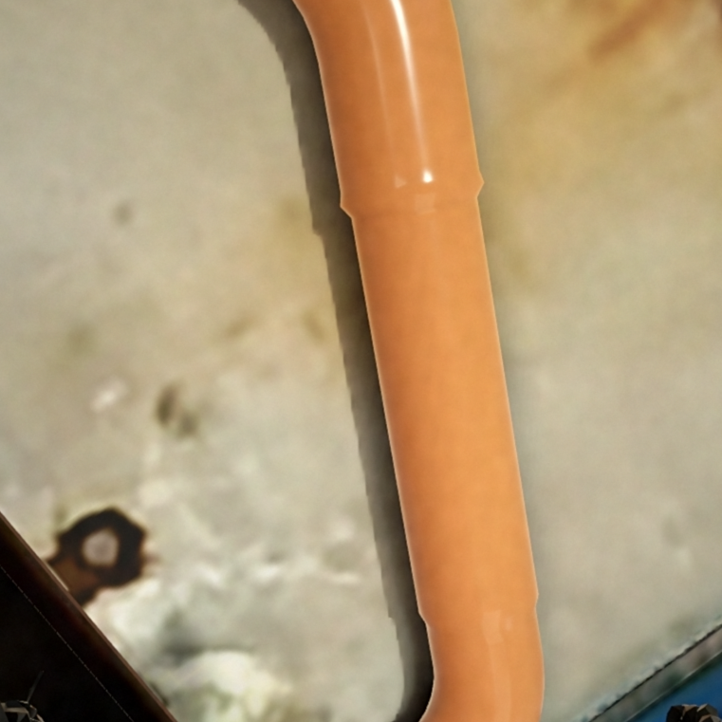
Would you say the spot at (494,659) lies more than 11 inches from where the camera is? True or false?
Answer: false
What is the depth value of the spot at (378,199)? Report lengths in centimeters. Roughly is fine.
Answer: approximately 19 centimeters
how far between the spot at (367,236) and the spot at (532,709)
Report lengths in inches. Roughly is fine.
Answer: approximately 4 inches
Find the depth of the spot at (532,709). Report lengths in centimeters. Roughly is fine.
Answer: approximately 21 centimeters
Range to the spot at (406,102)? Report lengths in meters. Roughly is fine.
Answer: approximately 0.19 meters
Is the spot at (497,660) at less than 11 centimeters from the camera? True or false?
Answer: false
